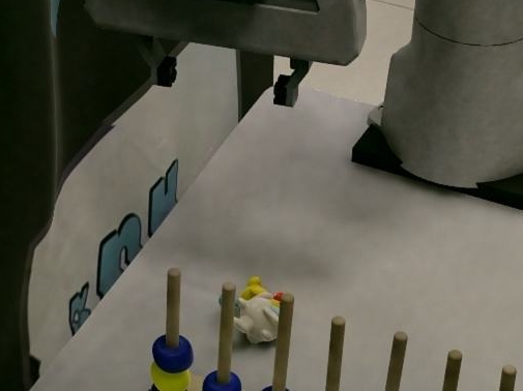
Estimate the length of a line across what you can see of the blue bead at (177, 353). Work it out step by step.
True size ≈ 2.9 cm
Edges: (152, 353), (193, 353)
Size in pixels = 193 − 152 = 41 px
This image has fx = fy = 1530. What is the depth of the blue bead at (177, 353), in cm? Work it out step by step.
Distance from the camera = focal length × true size ÷ size in pixels = 1530 × 2.9 ÷ 41 = 108.2 cm
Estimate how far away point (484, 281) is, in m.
1.290
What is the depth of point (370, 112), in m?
1.468
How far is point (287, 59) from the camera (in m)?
3.039
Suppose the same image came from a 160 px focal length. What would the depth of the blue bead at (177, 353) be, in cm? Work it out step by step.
Distance from the camera = focal length × true size ÷ size in pixels = 160 × 2.9 ÷ 41 = 11.3 cm
